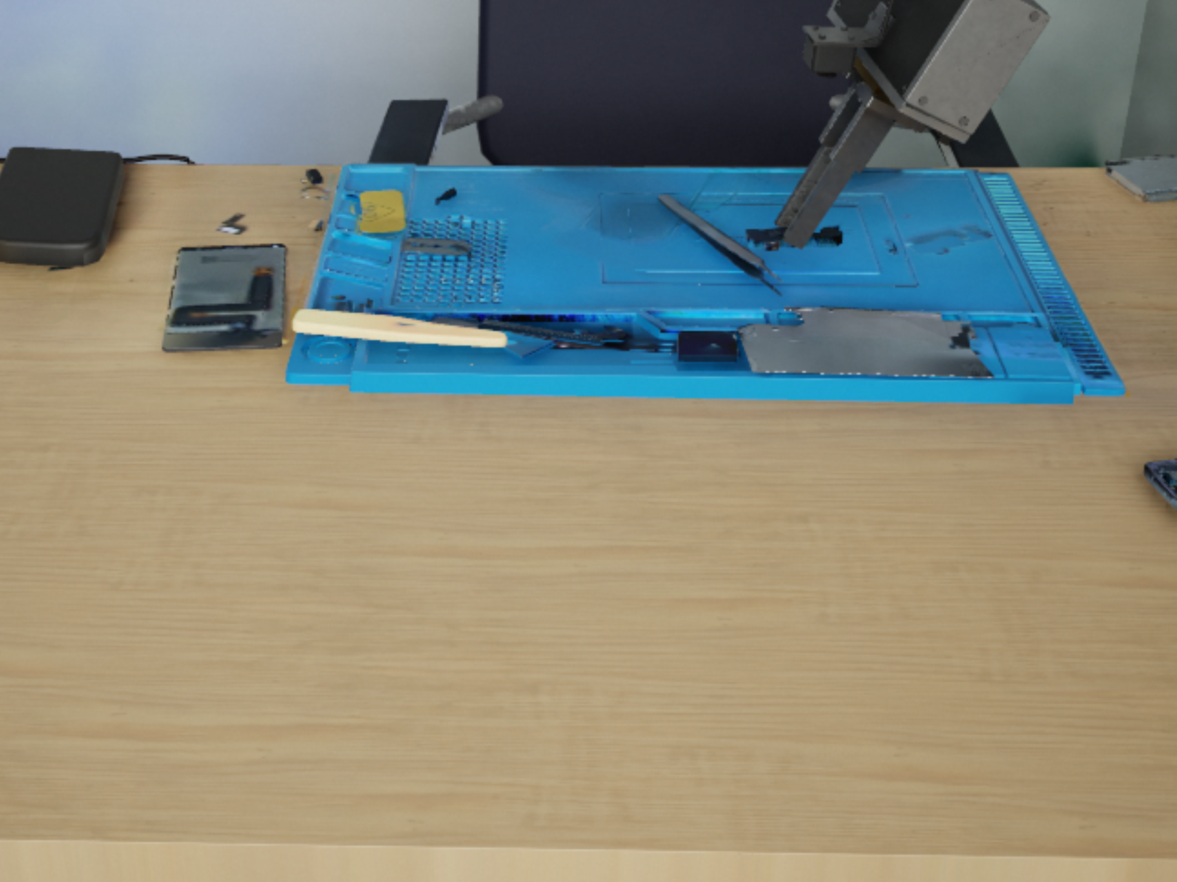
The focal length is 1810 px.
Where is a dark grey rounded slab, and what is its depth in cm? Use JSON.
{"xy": [19, 219], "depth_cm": 114.6}
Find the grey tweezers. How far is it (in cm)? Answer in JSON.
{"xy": [672, 204], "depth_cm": 118.2}
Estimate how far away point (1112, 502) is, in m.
0.88
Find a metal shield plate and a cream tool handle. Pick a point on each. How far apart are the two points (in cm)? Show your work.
Metal shield plate: at (815, 348), depth ≈ 99.0 cm
Cream tool handle: at (444, 335), depth ≈ 100.5 cm
Offset across the image ≈ 20.4 cm
Depth offset = 100.5 - 99.0 = 1.5 cm
Distance = sqrt(offset across the image^2 + depth offset^2) = sqrt(20.4^2 + 1.5^2) = 20.5 cm
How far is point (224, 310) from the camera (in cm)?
106.0
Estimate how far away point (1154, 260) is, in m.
1.12
